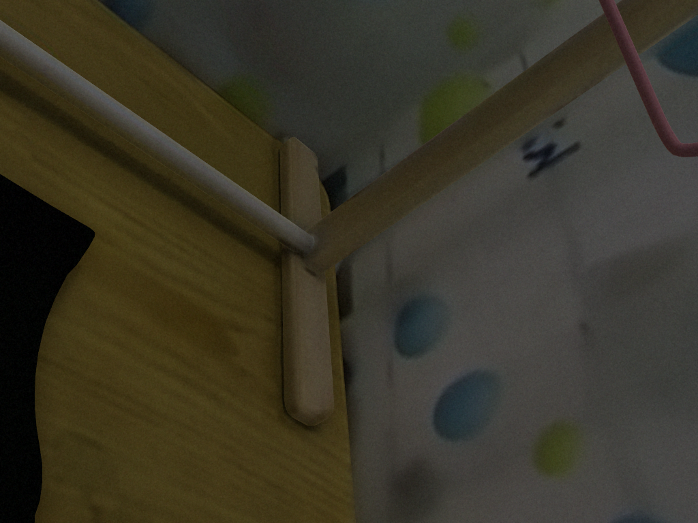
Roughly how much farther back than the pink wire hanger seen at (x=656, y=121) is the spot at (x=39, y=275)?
8.1 cm.

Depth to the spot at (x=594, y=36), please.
38.9 cm.

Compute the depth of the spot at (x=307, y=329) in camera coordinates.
42.8 cm.

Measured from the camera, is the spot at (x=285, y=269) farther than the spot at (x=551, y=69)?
Yes.

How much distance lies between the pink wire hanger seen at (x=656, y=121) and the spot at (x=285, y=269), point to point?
27.0 cm.

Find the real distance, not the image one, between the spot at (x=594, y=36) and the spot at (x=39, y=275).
26.8 cm.

